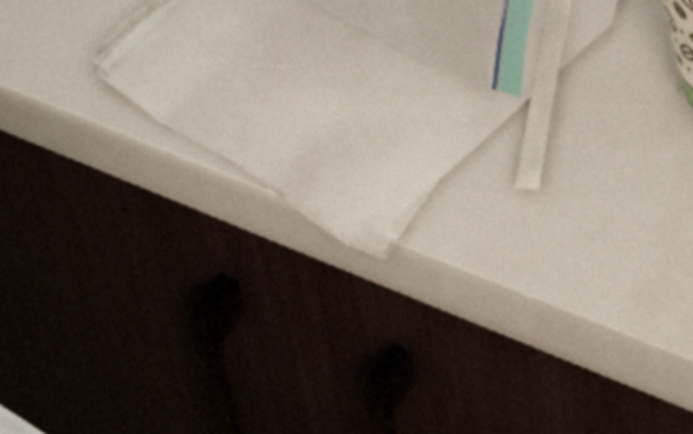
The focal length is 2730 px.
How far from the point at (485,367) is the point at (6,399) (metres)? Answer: 0.45
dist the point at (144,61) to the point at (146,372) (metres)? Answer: 0.25
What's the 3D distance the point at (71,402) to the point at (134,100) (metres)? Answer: 0.34
